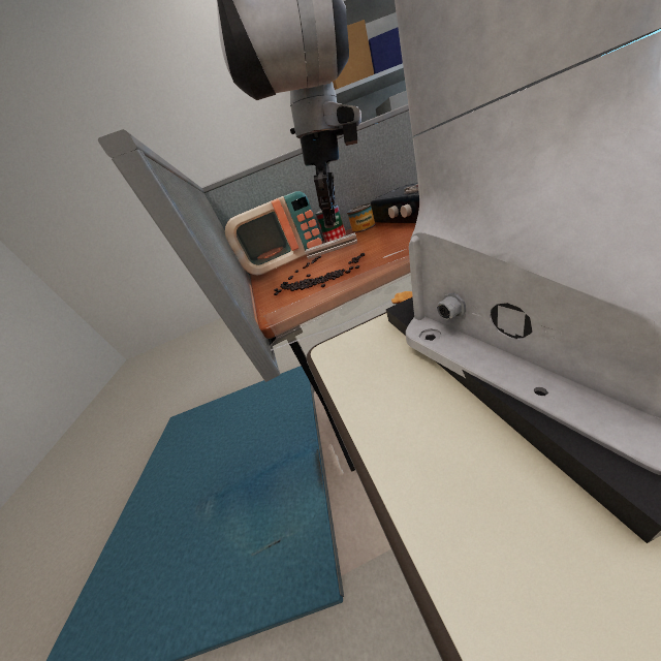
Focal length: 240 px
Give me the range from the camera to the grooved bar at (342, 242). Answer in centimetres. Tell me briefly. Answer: 58.8 cm or so.
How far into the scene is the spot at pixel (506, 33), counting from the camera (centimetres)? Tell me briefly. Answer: About 9.7 cm from the camera.
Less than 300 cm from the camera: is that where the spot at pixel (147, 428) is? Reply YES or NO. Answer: YES
